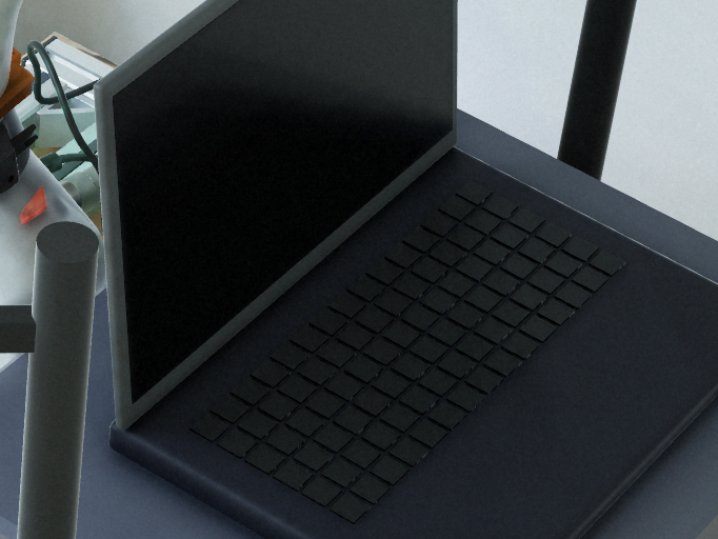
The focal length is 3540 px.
**Question:** Range to the open laptop computer at (526, 365)?
**Answer:** 213 centimeters

**Question:** how far away is the spot at pixel (377, 102) from the camera in this shot
**Answer:** 216 centimeters

**Question:** What's the z-distance of the spot at pixel (620, 204) from the camera?
**Answer:** 228 centimeters

**Question:** Please verify whether the lens is less than 100 centimeters from the spot at pixel (478, 200). Yes or no?
**Answer:** no

